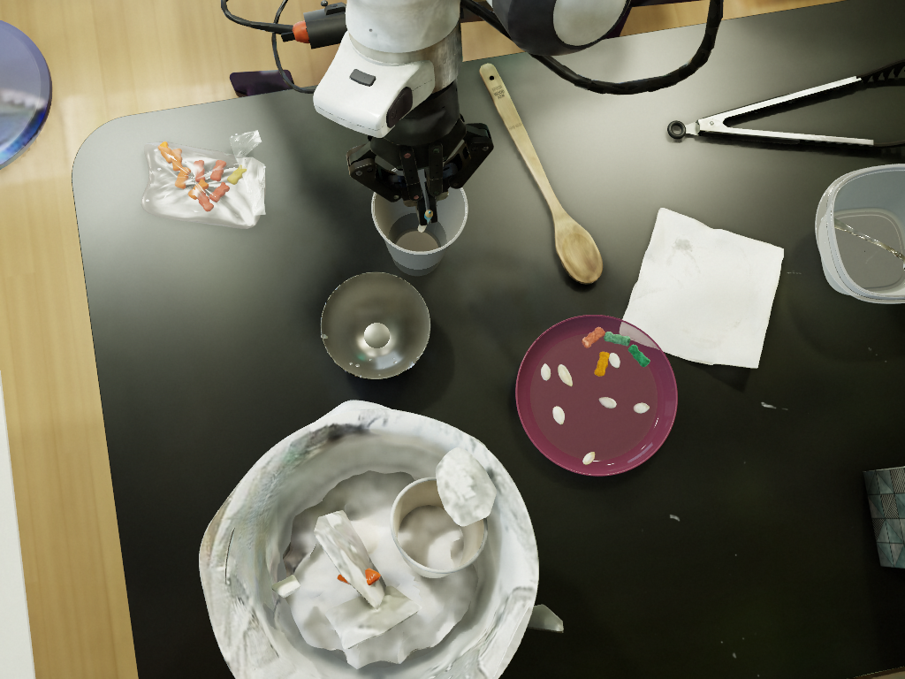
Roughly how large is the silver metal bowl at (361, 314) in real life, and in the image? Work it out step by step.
Physical size ≈ 12.2 cm
Edge pixels: (321, 326), (430, 326)
Size in pixels = 430 − 321 = 109 px
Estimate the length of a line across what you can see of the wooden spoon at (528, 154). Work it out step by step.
Physical size ≈ 30.1 cm
Edge pixels: (484, 64), (592, 282)
Size in pixels = √((592 − 484)² + (282 − 64)²) = 243 px
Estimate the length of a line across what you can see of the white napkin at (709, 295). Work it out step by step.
Physical size ≈ 15.9 cm
Edge pixels: (639, 272), (769, 315)
Size in pixels = √((769 − 639)² + (315 − 272)²) = 137 px
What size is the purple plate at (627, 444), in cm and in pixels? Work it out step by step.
Physical size ≈ 18.8 cm
Edge pixels: (538, 336), (654, 453)
Size in pixels = √((654 − 538)² + (453 − 336)²) = 165 px
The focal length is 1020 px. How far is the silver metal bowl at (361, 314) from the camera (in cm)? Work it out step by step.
Depth = focal length × physical size / size in pixels = 1020 × 12.2 / 109 = 114.2 cm
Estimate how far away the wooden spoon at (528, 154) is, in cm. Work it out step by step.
Depth = focal length × physical size / size in pixels = 1020 × 30.1 / 243 = 126.3 cm
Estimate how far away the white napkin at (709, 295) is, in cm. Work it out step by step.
Depth = focal length × physical size / size in pixels = 1020 × 15.9 / 137 = 118.4 cm
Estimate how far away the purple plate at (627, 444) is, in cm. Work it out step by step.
Depth = focal length × physical size / size in pixels = 1020 × 18.8 / 165 = 116.2 cm
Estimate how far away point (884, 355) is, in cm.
121.1
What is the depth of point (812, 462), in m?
1.182
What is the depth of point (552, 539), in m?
1.151
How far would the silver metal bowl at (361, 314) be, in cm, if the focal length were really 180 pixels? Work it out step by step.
Depth = focal length × physical size / size in pixels = 180 × 12.2 / 109 = 20.1 cm
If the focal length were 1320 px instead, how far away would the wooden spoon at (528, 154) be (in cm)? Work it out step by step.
Depth = focal length × physical size / size in pixels = 1320 × 30.1 / 243 = 163.5 cm
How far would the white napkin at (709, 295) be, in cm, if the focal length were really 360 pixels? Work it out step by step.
Depth = focal length × physical size / size in pixels = 360 × 15.9 / 137 = 41.8 cm
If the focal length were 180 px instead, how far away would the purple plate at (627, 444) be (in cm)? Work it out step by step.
Depth = focal length × physical size / size in pixels = 180 × 18.8 / 165 = 20.5 cm
